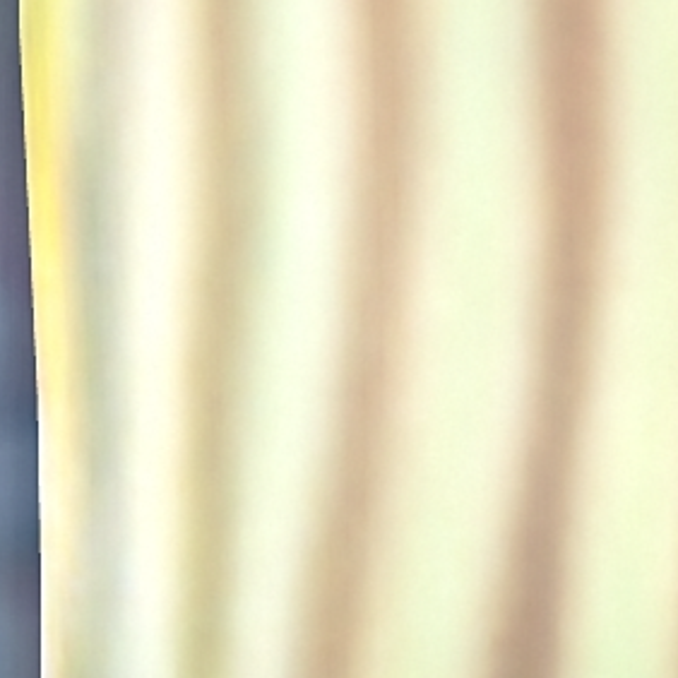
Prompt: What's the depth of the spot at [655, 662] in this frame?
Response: 8.2cm

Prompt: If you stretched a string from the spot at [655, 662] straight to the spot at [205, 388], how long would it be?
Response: 2.5cm

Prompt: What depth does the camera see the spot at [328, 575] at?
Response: 8.3cm

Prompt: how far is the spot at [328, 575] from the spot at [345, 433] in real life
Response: 0.7cm

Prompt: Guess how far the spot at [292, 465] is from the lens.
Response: 8.3cm

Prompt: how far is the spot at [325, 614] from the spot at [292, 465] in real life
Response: 0.7cm

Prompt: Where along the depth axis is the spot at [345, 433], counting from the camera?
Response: 8.2cm

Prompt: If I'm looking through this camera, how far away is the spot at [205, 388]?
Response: 8.5cm

